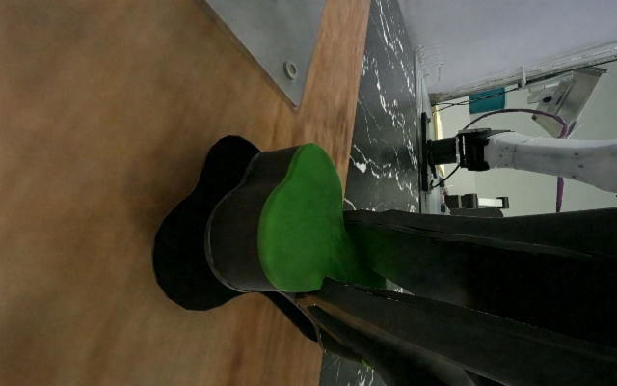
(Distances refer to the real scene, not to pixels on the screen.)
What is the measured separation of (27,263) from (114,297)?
0.050 ft

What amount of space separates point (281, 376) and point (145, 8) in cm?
12.6

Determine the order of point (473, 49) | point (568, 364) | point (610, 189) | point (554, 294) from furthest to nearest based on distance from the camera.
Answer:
1. point (473, 49)
2. point (610, 189)
3. point (554, 294)
4. point (568, 364)

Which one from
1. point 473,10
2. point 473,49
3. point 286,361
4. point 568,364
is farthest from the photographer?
point 473,49

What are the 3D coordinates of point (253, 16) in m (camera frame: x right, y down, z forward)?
(-0.021, -0.065, 0.083)

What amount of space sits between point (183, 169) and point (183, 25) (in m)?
0.041

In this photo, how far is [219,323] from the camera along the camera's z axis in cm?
6.7

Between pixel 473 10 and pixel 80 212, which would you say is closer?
pixel 80 212

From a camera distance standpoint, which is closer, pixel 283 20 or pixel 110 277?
pixel 110 277

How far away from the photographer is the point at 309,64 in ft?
0.386

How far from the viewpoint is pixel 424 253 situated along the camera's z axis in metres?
0.062

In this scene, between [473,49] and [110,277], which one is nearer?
[110,277]

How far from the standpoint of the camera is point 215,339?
6.6 centimetres

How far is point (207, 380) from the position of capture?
6.3 centimetres

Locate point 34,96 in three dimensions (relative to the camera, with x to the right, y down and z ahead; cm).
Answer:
(-4.9, -1.7, 4.0)

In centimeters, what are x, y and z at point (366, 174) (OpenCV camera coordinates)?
(5.8, -1.9, 22.2)

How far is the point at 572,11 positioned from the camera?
1.496ft

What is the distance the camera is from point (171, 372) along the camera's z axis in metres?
0.056

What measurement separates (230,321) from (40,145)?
6.2cm

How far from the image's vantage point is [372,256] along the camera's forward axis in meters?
0.071

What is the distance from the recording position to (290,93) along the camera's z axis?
9.9cm

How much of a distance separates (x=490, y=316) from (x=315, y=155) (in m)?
0.047

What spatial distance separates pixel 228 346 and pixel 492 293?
8.2 centimetres
